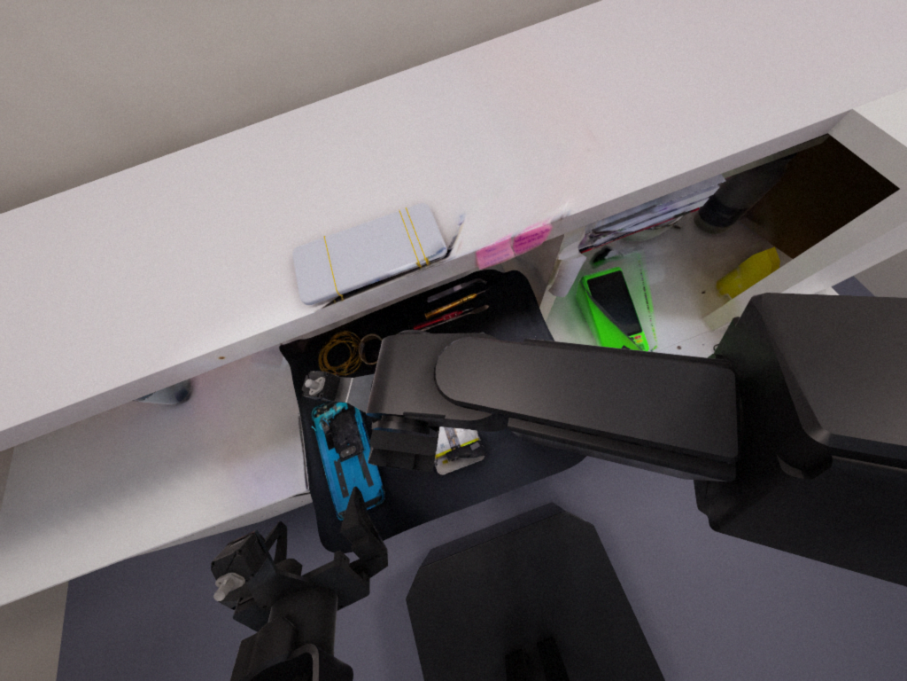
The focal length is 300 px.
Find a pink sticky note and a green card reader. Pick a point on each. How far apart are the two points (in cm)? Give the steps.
Pink sticky note: at (486, 260), depth ≈ 32.3 cm
Green card reader: at (614, 295), depth ≈ 57.5 cm
Difference in the image plane ≈ 27.0 cm
Depth difference = 57.5 - 32.3 = 25.2 cm
Distance = √(difference in the image plane² + depth difference²) = √(27.0² + 25.2²) = 36.9 cm
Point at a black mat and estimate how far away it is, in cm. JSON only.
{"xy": [519, 321], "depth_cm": 47.2}
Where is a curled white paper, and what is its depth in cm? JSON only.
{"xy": [569, 257], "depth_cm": 41.8}
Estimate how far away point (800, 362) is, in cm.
11.4
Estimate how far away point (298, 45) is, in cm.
40.9
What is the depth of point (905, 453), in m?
0.090
